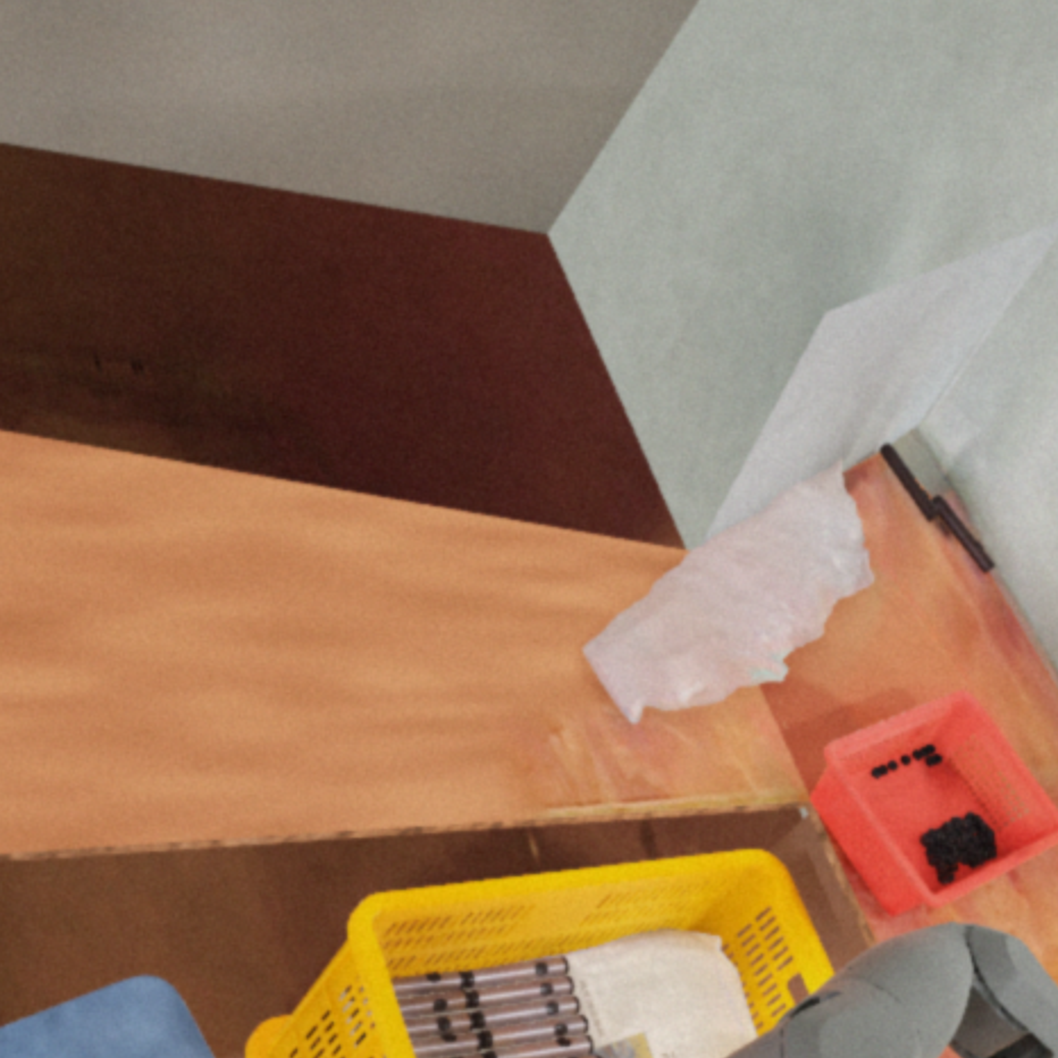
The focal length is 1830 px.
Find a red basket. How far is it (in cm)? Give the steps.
Location: (847, 802)
Opposite edges: (887, 720), (979, 885)
Apparent span = sqrt((979 - 887)^2 + (885 - 720)^2) = 189 px
Real span ≈ 23.9 cm
Depth = focal length * real span / apparent span = 1830 * 23.9 / 189 = 231.4 cm
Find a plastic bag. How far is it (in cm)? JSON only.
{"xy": [777, 598], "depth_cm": 245.1}
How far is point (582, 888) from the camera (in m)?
2.12
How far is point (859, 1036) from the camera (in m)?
1.44
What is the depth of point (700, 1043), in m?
2.27
